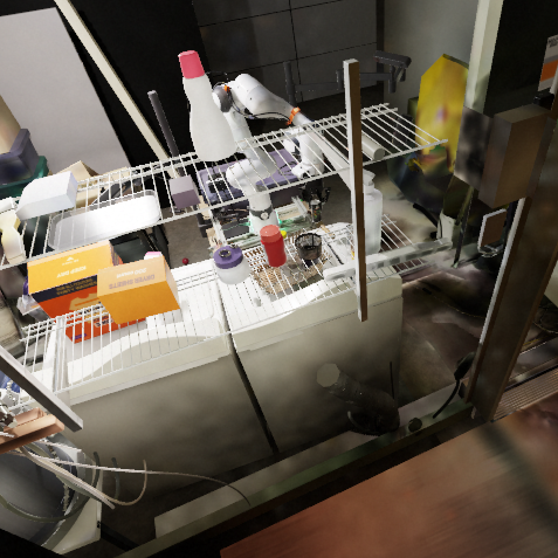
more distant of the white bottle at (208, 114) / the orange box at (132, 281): The orange box
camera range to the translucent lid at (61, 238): 0.9 m
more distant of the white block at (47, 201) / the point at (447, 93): The point at (447, 93)
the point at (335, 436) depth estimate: 2.0 m
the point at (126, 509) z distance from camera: 2.0 m
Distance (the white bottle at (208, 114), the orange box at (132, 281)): 0.5 m
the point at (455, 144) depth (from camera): 2.9 m
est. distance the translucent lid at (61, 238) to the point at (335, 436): 1.7 m
